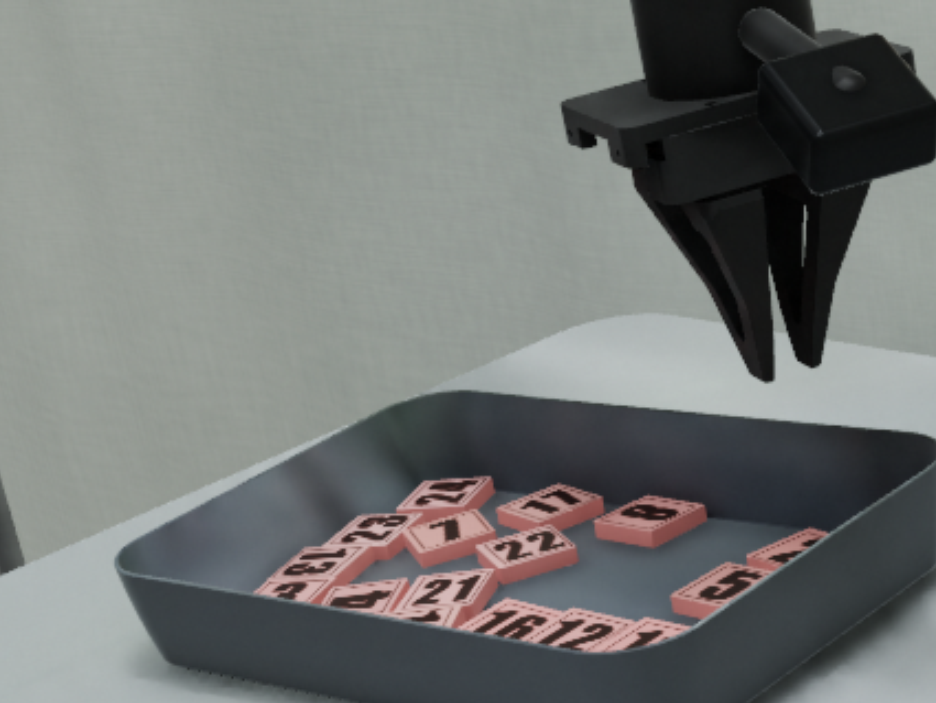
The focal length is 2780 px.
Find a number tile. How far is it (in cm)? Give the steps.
Pixel: (311, 567)
Edge pixels: (284, 565), (369, 565)
Apparent size = 369 - 284 = 85 px
Actual size ≈ 3.3 cm
Depth = focal length × actual size / apparent size = 2780 × 3.3 / 85 = 107.9 cm
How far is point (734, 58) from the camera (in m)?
0.867
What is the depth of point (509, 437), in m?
1.094
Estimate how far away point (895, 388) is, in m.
1.139
